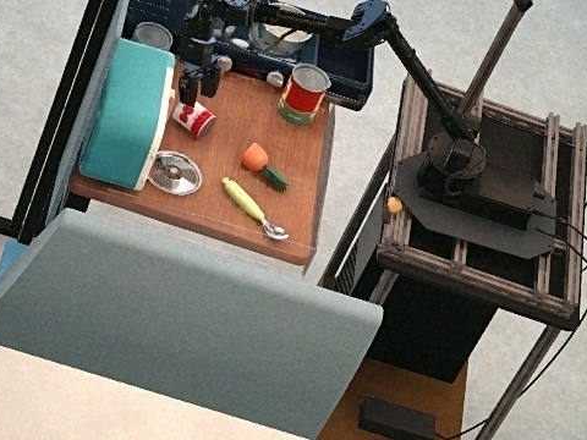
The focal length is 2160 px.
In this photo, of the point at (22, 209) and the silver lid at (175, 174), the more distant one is the point at (22, 209).
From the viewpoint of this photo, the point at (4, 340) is 3.4 meters away.
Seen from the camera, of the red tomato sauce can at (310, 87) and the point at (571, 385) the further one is the point at (571, 385).
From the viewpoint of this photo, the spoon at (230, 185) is 3.5 meters away.
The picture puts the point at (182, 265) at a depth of 3.2 meters.
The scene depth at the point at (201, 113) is 3.5 meters.
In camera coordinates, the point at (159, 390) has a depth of 3.5 meters.
